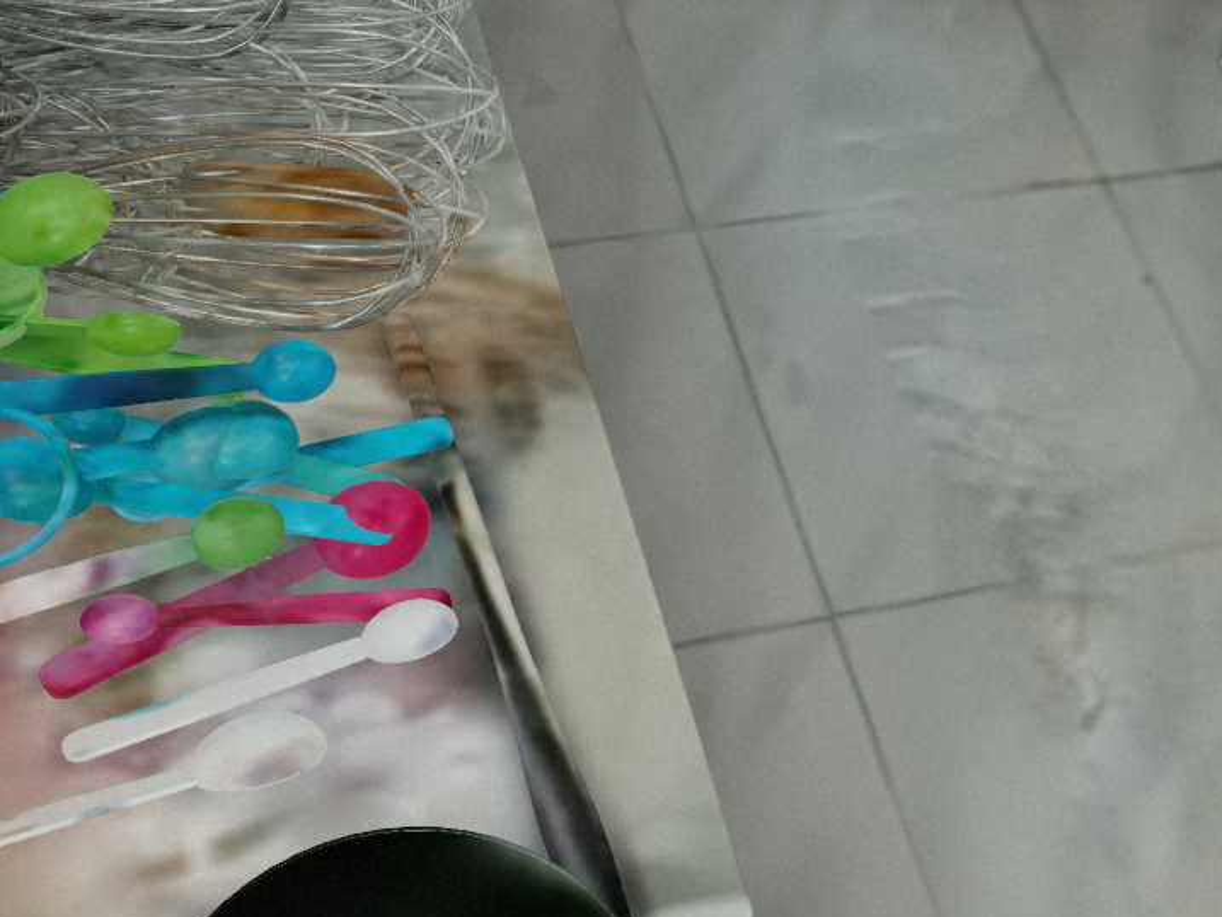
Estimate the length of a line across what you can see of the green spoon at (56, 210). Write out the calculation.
Actual span ≈ 2.7 cm
Edge pixels: (56, 172), (56, 264)
Span in the image = 264 - 172 = 92 px
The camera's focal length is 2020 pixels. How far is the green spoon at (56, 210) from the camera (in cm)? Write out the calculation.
Depth = focal length · actual span / span in the image = 2020 · 2.7 / 92 = 59.3 cm
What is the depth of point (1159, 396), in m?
1.762
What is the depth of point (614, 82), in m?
1.851
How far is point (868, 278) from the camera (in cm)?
177.5
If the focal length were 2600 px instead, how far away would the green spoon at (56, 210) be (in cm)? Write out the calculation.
Depth = focal length · actual span / span in the image = 2600 · 2.7 / 92 = 76.3 cm
